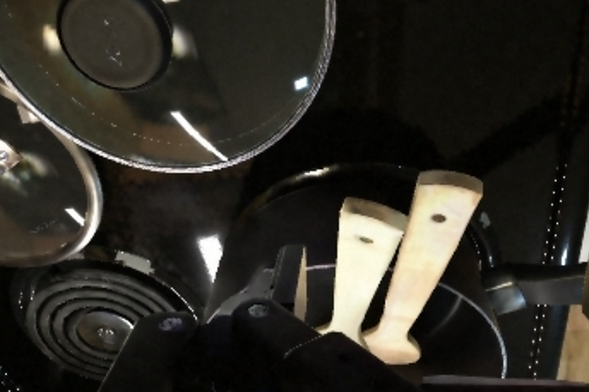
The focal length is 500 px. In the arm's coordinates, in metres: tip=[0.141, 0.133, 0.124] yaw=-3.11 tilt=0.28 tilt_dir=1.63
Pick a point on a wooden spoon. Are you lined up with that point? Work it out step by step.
Wooden spoon: at (370, 261)
Where the gripper would land: (421, 197)
Offset right in the picture ≈ -0.018 m
Offset up in the picture ≈ -0.043 m
Picture right, in the arm's axes = (cos(yaw), sin(yaw)) = (cos(-3.11), sin(-3.11)) = (-1.000, -0.032)
Picture up, in the arm's axes = (-sin(yaw), cos(yaw)) = (0.032, -1.000)
Move = offset right × picture right + offset up × picture up = -0.018 × (-1.000, -0.032) + (-0.043) × (0.032, -1.000) = (0.017, 0.044) m
New position = tip + move = (0.141, 0.133) + (0.017, 0.044) = (0.158, 0.177) m
Length of the move = √(0.017² + 0.044²) = 0.047 m
Lined up (within 0.02 m)? 0.047 ≥ 0.02, so no
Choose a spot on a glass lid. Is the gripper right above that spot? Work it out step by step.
Glass lid: at (5, 199)
Where the gripper would land: (421, 197)
Offset right in the picture ≈ -0.277 m
Offset up in the picture ≈ -0.088 m
Picture right, in the arm's axes = (cos(yaw), sin(yaw)) = (cos(-3.11), sin(-3.11)) = (-1.000, -0.032)
Picture up, in the arm's axes = (-sin(yaw), cos(yaw)) = (0.032, -1.000)
Move = offset right × picture right + offset up × picture up = -0.277 × (-1.000, -0.032) + (-0.088) × (0.032, -1.000) = (0.274, 0.097) m
New position = tip + move = (0.141, 0.133) + (0.274, 0.097) = (0.415, 0.230) m
Length of the move = √(0.274² + 0.097²) = 0.291 m
Lined up (within 0.02 m)? 0.291 ≥ 0.02, so no
